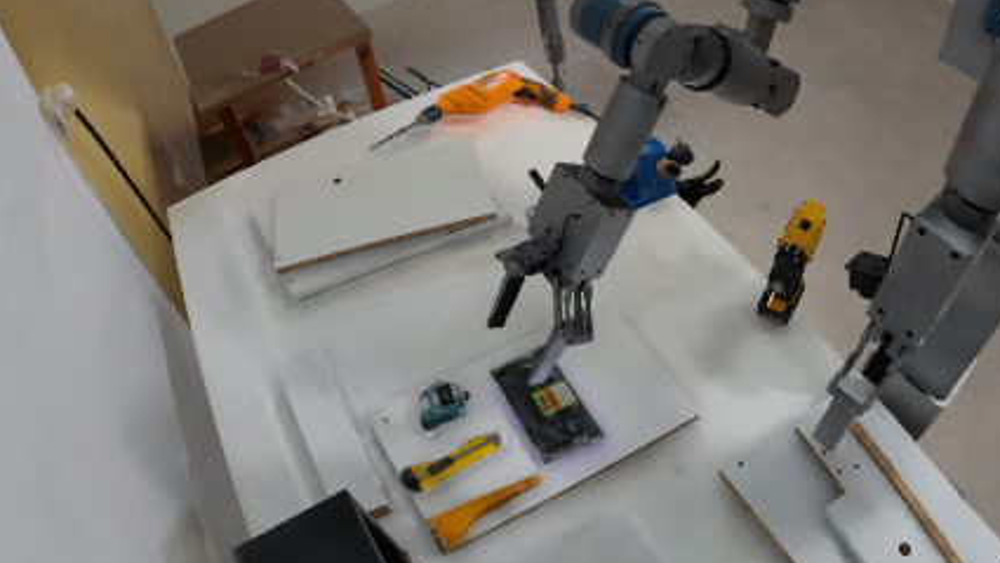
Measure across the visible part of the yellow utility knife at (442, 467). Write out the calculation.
Actual size ≈ 14.8 cm
Endpoints: (402, 485), (508, 439)
Size in the image = √((508 - 402)² + (485 - 439)²) = 116 px
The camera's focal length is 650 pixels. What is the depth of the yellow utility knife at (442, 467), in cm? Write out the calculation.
Distance from the camera = focal length · actual size / size in the image = 650 · 14.8 / 116 = 82.9 cm
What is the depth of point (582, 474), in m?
0.815
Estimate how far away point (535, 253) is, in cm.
60.0
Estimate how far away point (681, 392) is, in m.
0.870
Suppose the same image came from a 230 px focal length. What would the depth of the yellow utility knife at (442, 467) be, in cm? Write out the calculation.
Distance from the camera = focal length · actual size / size in the image = 230 · 14.8 / 116 = 29.3 cm
